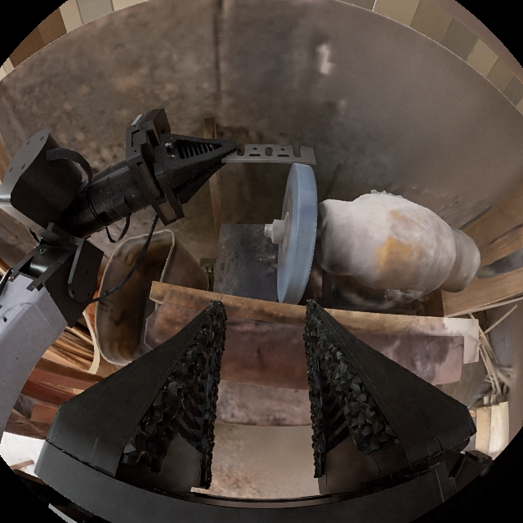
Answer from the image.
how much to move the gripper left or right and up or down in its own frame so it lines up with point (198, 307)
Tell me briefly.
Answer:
You'd move 0.046 meters to the left and 0.037 meters down.
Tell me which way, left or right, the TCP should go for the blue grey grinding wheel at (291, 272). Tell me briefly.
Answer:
Right, as far as I can tell.
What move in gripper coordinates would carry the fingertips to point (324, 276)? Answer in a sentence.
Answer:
You'd move 0.085 meters to the right, 0.105 meters down and 0.178 meters forward.
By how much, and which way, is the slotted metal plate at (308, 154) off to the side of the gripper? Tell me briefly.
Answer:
0.044 meters to the right.
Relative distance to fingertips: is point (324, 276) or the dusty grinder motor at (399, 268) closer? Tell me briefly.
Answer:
The answer is the dusty grinder motor at (399, 268).
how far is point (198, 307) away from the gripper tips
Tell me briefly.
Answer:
I'd put it at 0.071 meters.
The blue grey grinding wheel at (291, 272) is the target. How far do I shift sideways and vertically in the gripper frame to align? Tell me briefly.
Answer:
You'd move 0.020 meters to the right and 0.021 meters down.
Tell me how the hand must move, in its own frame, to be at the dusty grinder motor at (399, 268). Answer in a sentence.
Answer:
Move 0.114 meters to the right, 0.020 meters down and 0.067 meters forward.
